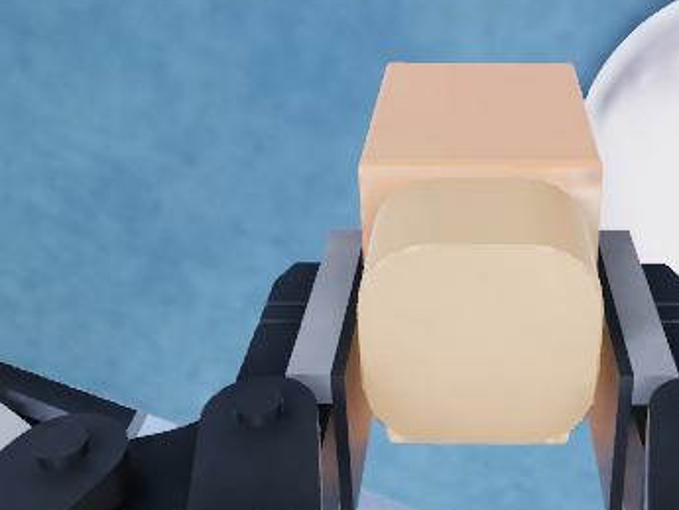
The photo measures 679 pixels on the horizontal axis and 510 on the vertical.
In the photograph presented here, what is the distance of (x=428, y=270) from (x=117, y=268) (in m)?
0.283

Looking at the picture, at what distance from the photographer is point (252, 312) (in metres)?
0.369

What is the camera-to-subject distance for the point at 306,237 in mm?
349

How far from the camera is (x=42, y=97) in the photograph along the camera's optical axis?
0.337 meters

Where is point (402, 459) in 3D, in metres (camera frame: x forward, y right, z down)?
(0.396, 0.027, 0.085)

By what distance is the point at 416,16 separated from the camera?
0.986 feet

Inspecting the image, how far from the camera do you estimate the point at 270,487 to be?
0.090m

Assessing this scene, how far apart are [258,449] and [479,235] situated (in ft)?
0.104

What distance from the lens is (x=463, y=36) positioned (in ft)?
0.989

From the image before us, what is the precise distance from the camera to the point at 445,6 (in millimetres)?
297

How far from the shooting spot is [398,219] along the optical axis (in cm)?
10.7

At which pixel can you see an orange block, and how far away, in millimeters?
[500,227], 102 millimeters

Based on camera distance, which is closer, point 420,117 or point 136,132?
point 420,117

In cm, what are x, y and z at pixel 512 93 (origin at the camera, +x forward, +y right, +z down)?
(13.3, 2.6, -2.4)

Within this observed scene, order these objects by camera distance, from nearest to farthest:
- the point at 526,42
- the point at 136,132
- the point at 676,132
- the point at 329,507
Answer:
the point at 329,507 < the point at 676,132 < the point at 526,42 < the point at 136,132

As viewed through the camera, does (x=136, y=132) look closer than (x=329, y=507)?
No

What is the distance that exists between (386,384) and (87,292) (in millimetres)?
285

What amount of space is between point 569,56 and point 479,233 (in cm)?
21.7
